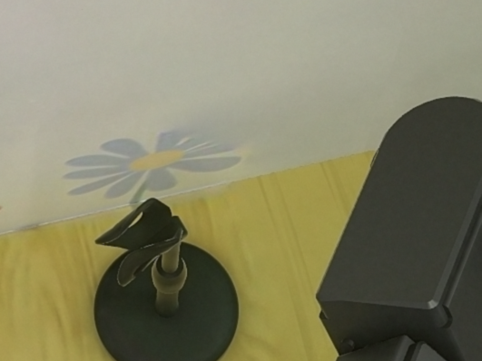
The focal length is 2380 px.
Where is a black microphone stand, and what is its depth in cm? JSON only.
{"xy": [192, 306], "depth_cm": 178.7}
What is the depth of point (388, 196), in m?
1.44
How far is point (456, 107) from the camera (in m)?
1.47
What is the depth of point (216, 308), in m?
1.79
